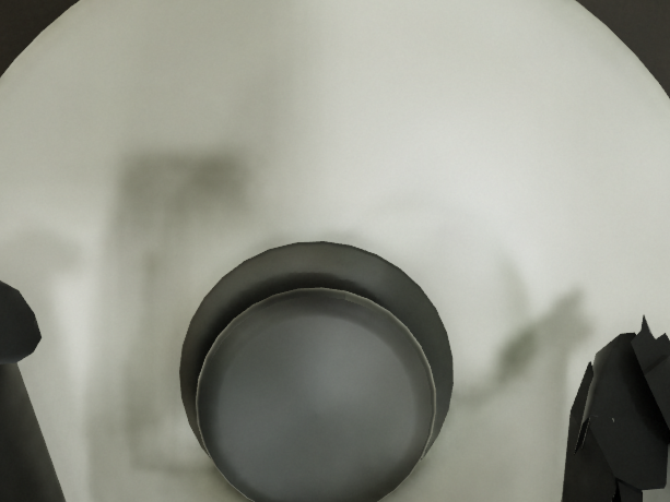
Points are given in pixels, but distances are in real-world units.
The estimated distance from the spot at (621, 479) to the spot at (194, 51) is 92 millimetres.
The estimated distance from the spot at (325, 145) to the spot at (483, 155) is 27 millimetres.
The estimated distance from the spot at (595, 319) to the spot at (318, 108) is 60 millimetres.
Looking through the camera, the spot at (595, 319) is about 143 millimetres away.
